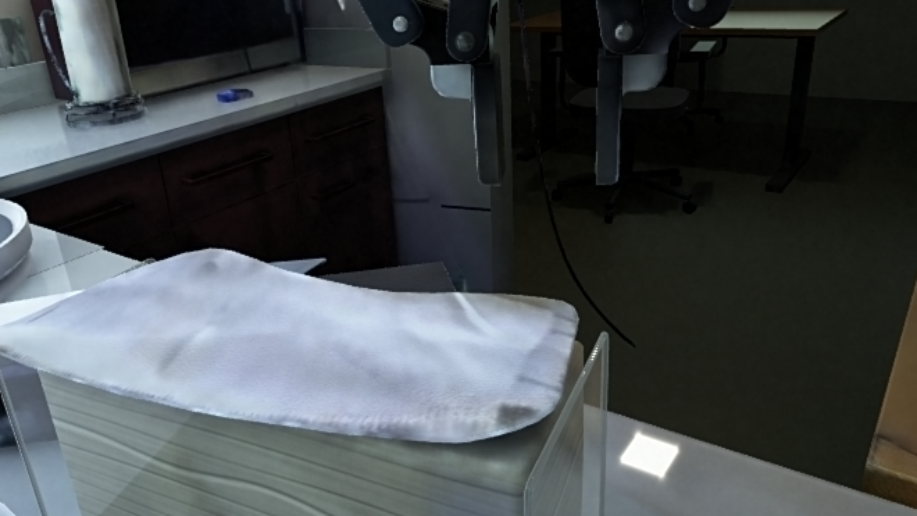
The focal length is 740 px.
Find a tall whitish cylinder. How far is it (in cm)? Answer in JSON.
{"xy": [92, 53], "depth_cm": 152.3}
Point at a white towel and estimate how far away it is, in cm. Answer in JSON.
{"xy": [252, 362], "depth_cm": 27.8}
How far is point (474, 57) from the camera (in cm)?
21.3
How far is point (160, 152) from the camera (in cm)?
148.0
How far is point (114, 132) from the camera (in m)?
1.50
